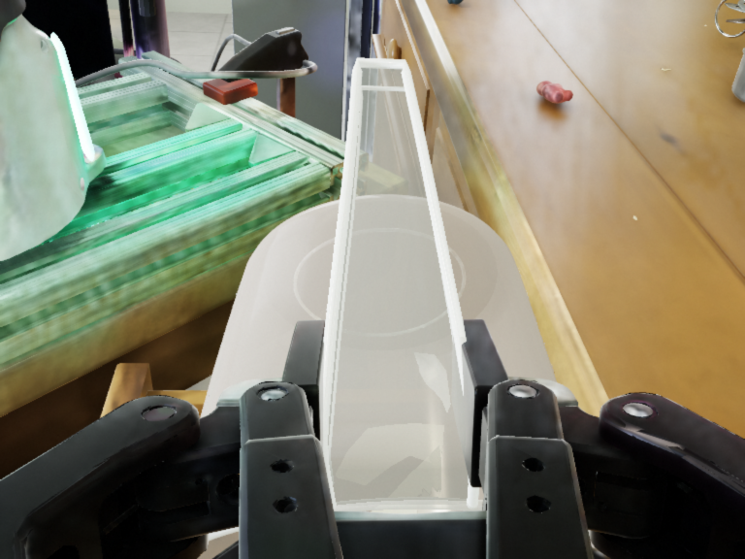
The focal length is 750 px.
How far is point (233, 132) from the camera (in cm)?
56.9
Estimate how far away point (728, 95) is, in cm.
48.6
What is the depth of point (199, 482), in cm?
12.4
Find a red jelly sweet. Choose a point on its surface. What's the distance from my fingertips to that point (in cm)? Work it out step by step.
Where the fingertips would meet: pixel (390, 358), depth: about 17.6 cm
Red jelly sweet: pixel (557, 91), depth: about 44.6 cm
Ahead = object depth - fingertip depth = 44.6 - 17.6 = 27.0 cm
Right of the fingertips: about 10.6 cm
Down from the fingertips: about -13.1 cm
Total distance = sqrt(ahead^2 + right^2 + down^2) = sqrt(27.0^2 + 10.6^2 + (-13.1)^2) = 31.8 cm
